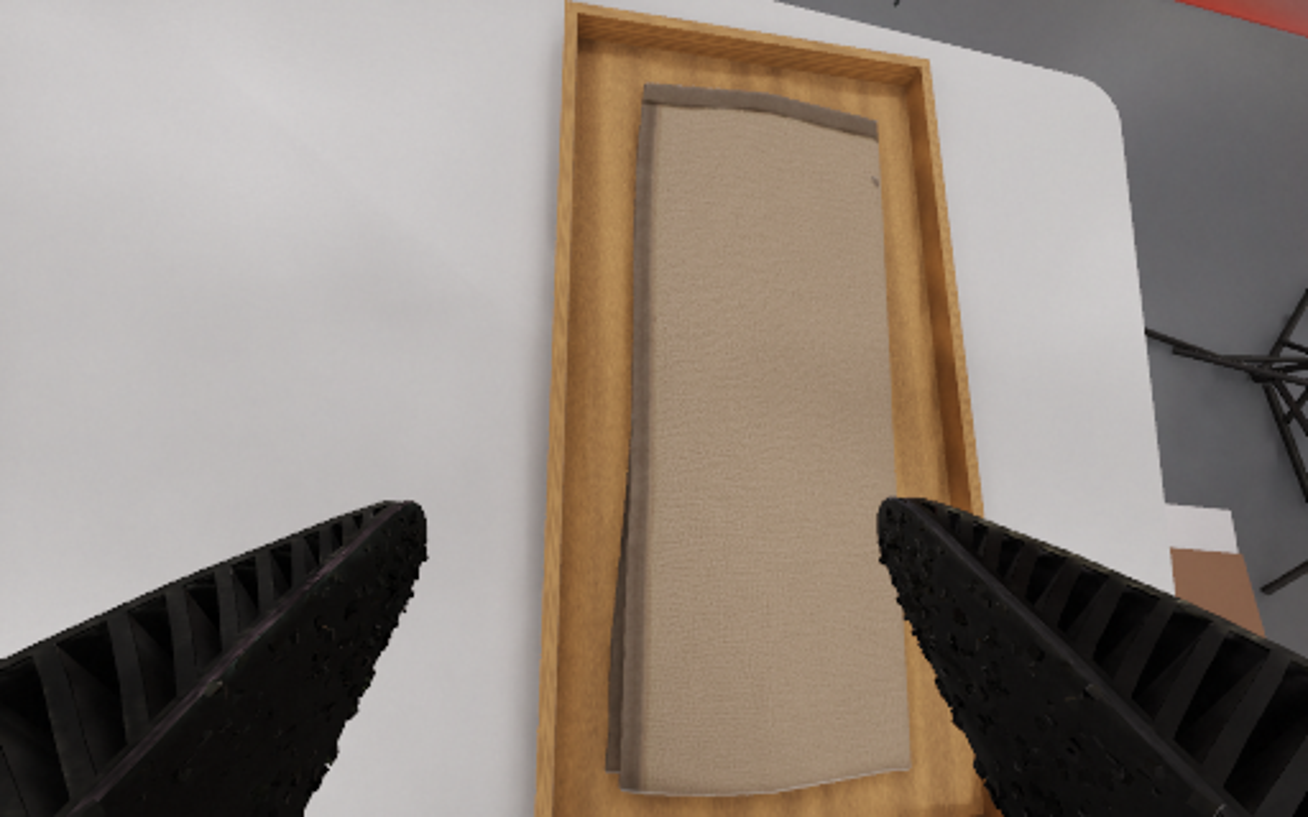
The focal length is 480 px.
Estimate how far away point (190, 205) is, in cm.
27.2
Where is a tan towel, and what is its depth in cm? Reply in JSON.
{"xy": [719, 511], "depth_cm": 26.9}
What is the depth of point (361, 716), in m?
0.24
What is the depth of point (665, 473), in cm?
27.1
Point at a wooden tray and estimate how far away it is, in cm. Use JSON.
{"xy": [849, 62], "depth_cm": 34.3}
